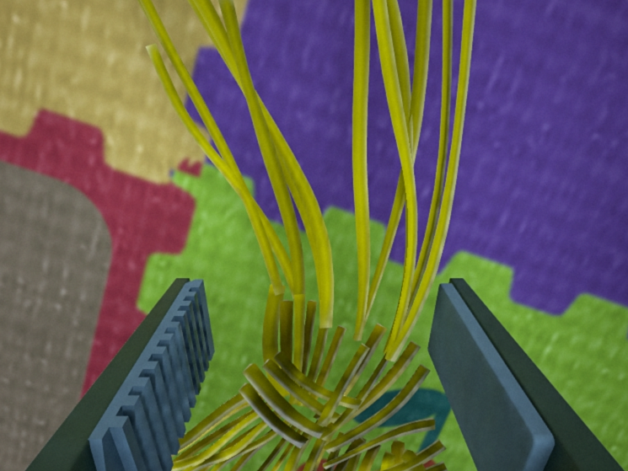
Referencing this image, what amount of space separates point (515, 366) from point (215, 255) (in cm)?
12.2

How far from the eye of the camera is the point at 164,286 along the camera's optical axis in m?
0.157

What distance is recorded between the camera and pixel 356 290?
15.8 cm

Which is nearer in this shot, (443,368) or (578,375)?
(443,368)

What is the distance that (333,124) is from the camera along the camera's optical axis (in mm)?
147

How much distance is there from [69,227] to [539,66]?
0.202 metres

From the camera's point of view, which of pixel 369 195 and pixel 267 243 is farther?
pixel 369 195

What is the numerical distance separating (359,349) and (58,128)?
14.7cm

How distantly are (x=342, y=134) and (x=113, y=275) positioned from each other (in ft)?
0.380

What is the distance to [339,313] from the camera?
0.522ft

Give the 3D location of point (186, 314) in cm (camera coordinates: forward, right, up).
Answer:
(8.0, -2.9, -1.8)

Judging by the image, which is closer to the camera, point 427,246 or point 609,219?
point 427,246

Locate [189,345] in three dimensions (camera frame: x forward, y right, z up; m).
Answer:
(0.081, -0.029, -0.025)

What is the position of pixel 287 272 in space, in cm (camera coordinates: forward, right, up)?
(9.4, -0.7, -1.0)

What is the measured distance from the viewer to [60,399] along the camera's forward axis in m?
0.166

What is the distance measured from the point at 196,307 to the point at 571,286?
158 millimetres

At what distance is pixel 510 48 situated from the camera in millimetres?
143

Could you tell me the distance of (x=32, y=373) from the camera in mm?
164

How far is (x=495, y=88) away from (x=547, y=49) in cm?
2.3

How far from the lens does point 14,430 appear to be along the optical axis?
168 millimetres

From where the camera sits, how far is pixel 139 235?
0.506 ft
